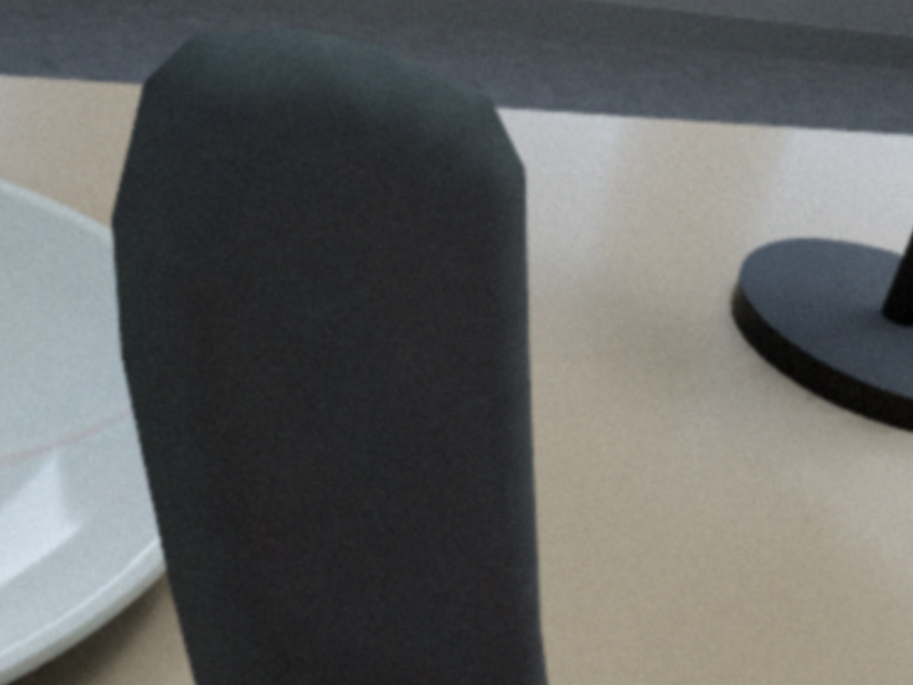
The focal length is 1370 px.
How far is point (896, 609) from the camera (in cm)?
30.3
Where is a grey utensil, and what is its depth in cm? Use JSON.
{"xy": [284, 358], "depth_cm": 5.0}
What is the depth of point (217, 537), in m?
0.054
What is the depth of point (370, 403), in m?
0.053
